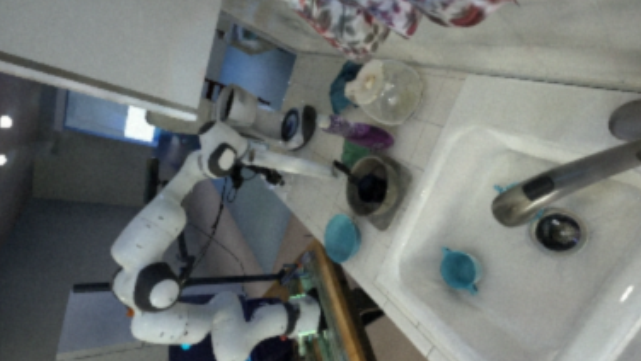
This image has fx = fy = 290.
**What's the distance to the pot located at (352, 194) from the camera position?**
Around 824 mm.

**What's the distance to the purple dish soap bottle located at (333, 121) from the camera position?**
Around 682 mm.

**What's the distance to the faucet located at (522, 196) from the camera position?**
Around 326 mm.

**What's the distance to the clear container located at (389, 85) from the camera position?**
Around 665 mm.

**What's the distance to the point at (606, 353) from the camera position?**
Around 385 mm.

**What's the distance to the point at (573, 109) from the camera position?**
Around 458 mm.

